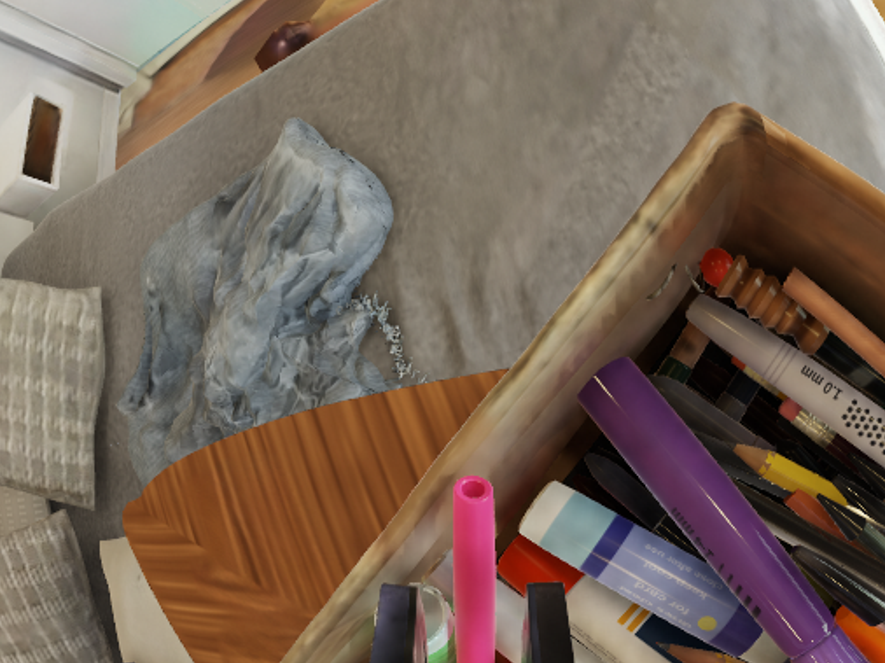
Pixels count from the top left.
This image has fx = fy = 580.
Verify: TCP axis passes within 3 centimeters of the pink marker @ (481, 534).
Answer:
Yep.
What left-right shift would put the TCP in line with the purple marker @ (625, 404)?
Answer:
Probably 3.9 centimeters to the right.
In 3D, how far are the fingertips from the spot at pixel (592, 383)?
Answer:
The fingertips are 6.9 centimeters from the spot at pixel (592, 383).
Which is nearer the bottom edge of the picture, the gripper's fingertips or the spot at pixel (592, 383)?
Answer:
The gripper's fingertips are nearer the bottom of the picture than the spot at pixel (592, 383).
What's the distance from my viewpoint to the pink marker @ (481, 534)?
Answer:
Depth: 10.4 centimeters.
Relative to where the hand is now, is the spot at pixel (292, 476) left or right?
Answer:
The spot at pixel (292, 476)? left.
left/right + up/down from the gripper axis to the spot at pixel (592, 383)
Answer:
The in-plane displacement from the gripper axis to the spot at pixel (592, 383) amounts to 3.1 centimeters to the right and 1.1 centimeters up.
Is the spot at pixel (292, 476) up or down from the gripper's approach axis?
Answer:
For pointing at the spot at pixel (292, 476), the required vertical shift in the gripper frame is down.
